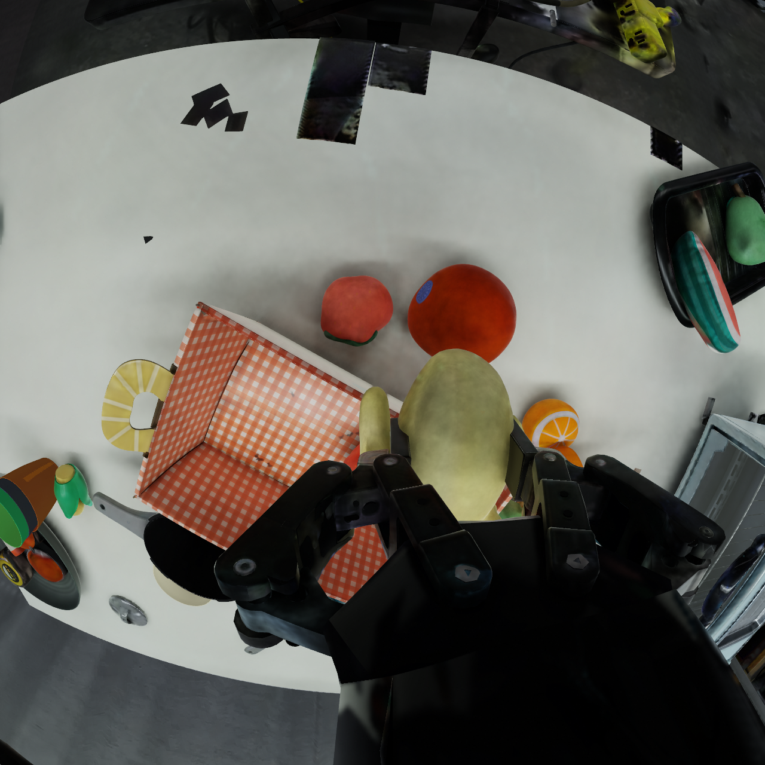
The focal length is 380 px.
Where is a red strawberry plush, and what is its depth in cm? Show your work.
Location: (346, 323)
Edge pixels: (321, 308), (392, 313)
Apparent size = sqrt((392 - 321)^2 + (313 - 308)^2) = 71 px
Real size: about 5.5 cm
Distance = focal length * real size / apparent size = 380 * 5.5 / 71 = 29.4 cm
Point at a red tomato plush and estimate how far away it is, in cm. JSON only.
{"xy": [483, 309], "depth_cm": 24.6}
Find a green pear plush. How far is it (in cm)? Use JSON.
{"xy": [751, 251], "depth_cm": 26.7}
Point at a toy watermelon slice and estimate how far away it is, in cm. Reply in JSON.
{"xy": [691, 279], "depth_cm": 27.4}
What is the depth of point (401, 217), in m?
0.297
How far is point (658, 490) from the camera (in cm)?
9.6
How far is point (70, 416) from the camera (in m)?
0.340
